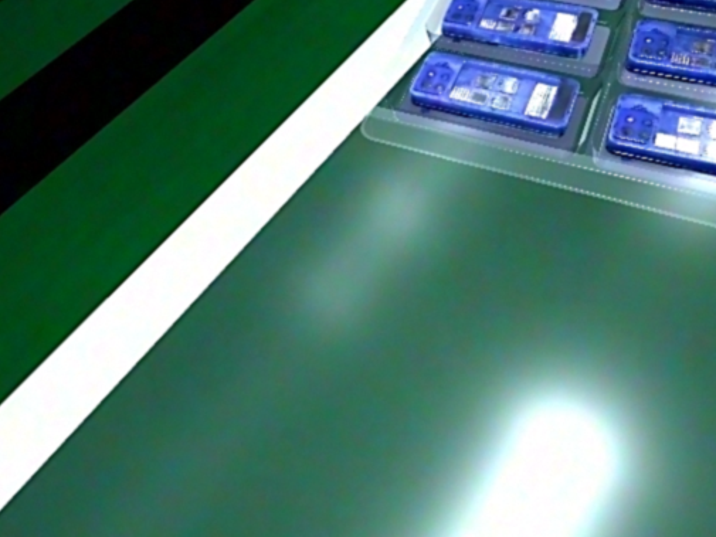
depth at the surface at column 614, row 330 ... 35.0 cm
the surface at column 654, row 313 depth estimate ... 35.2 cm
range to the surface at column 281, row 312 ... 39.2 cm
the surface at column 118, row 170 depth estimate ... 48.0 cm
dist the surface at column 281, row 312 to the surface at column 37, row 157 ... 27.6 cm
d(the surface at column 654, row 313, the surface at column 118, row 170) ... 42.1 cm
